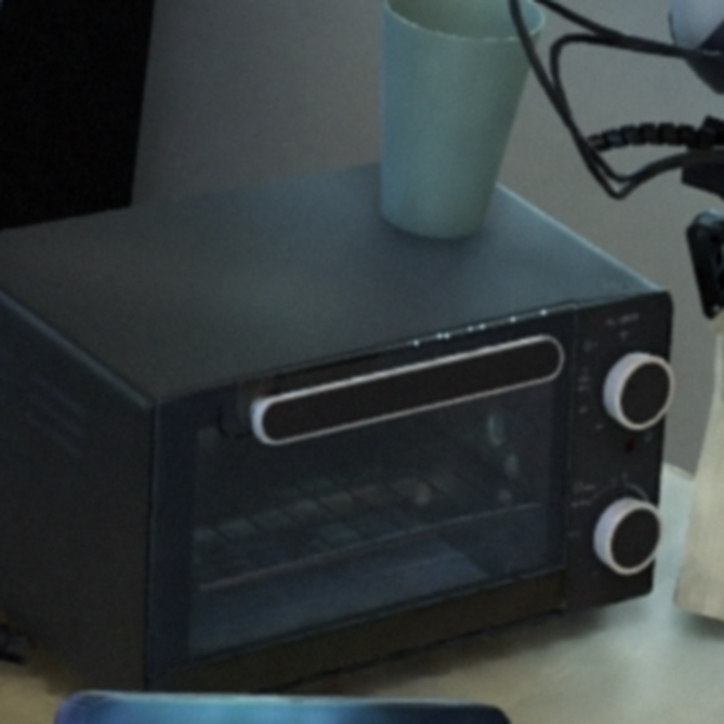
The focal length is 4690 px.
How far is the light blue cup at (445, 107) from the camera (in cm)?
262.1
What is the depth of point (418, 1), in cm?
264.5
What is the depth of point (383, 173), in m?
2.65
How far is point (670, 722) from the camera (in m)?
2.63
